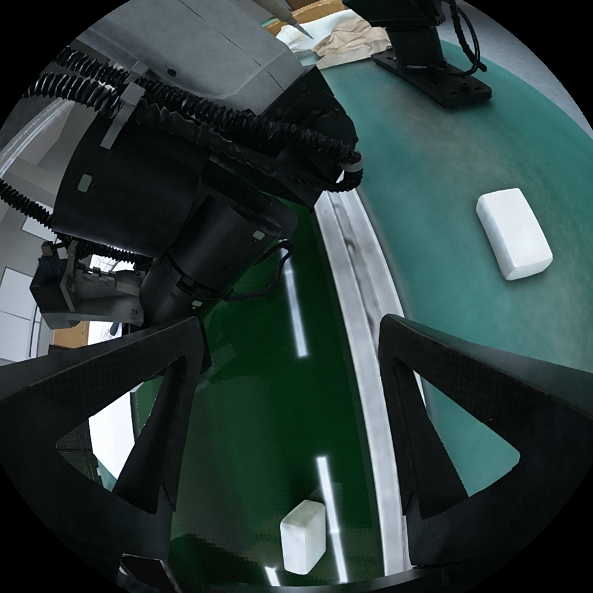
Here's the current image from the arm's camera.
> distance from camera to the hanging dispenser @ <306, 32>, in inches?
8.6
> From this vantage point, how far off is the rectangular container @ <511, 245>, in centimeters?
9.5
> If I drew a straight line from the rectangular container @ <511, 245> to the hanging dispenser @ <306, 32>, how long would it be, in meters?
0.459
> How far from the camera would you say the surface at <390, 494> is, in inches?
4.2
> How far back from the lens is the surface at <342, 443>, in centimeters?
13.7
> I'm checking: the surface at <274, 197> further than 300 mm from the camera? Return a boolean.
false
